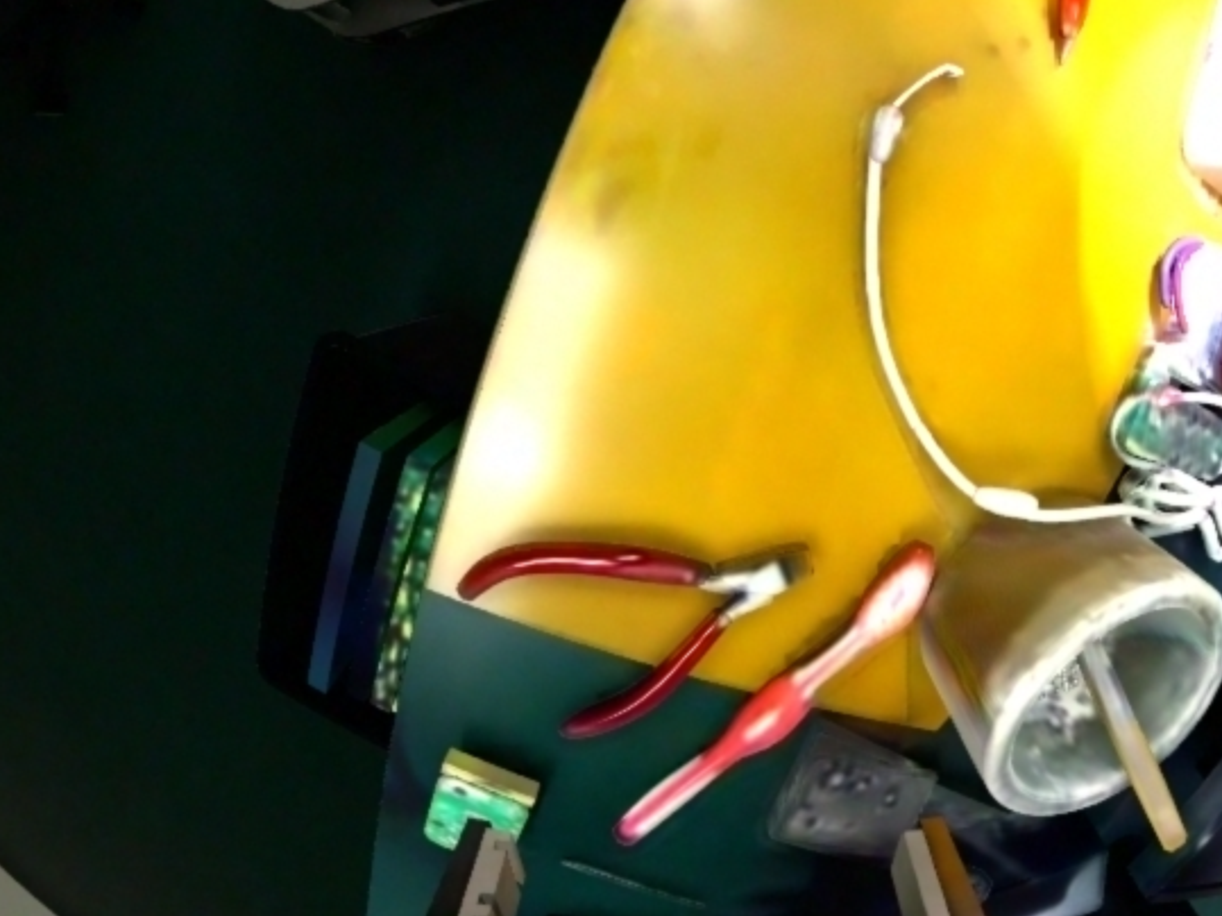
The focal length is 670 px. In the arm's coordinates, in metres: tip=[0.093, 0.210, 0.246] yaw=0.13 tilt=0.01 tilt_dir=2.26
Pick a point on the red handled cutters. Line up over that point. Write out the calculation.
Red handled cutters: at (769, 565)
Going straight down, the gripper lands at: (708, 496)
Gap right in the image ~ 0.020 m
Gap up in the image ~ -0.022 m
Image right, in the arm's axes = (cos(yaw), sin(yaw)) = (cos(0.13), sin(0.13)) = (0.992, 0.130)
Image up, in the arm's axes = (-sin(yaw), cos(yaw)) = (-0.130, 0.992)
Move = gap right * image right + gap up * image up = 0.020 * (0.992, 0.130) + (-0.022) * (-0.130, 0.992) = (0.023, -0.019) m
Goal = tip + move = (0.093, 0.210) + (0.023, -0.019) = (0.116, 0.191) m
Length of the move = sqrt(0.023**2 + (-0.019)**2) = 0.030 m
Lined up to begin with (within 0.02 m)? 0.030 >= 0.02, so no
